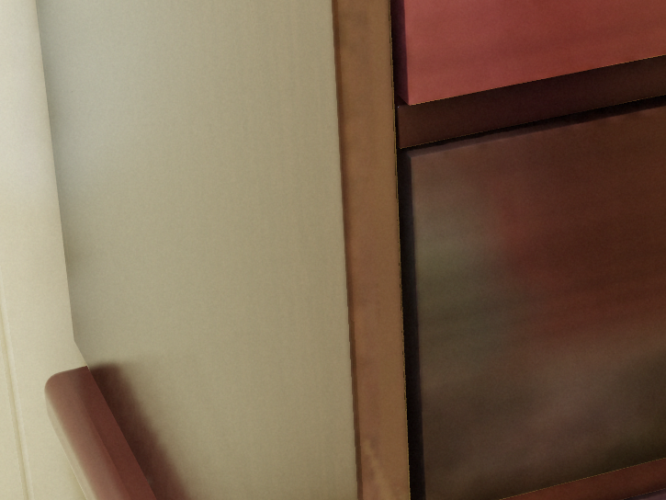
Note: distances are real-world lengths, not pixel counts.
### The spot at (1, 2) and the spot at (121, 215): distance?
approx. 0.185 m

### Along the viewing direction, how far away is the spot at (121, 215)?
approx. 1.129 m

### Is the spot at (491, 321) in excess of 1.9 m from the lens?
no

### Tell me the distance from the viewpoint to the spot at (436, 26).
approx. 0.735 m

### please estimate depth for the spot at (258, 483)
approx. 0.953 m

